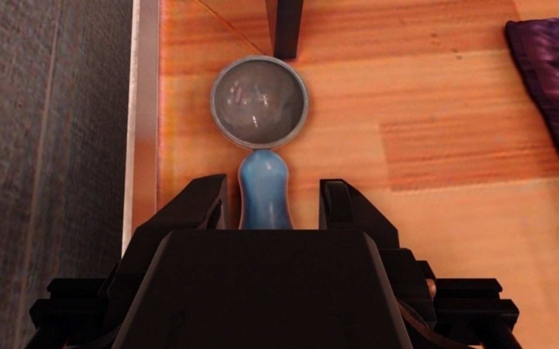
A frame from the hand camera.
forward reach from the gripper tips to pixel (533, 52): 58 millimeters.
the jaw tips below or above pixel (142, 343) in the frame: Above.
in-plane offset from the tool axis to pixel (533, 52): Right by 107 millimeters, up by 41 millimeters.
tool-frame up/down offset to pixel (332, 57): Up by 37 millimeters.
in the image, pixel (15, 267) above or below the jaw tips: Below.
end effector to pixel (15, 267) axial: 20 millimeters.
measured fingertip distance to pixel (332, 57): 83 millimeters.
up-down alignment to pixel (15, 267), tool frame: Down by 39 millimeters.
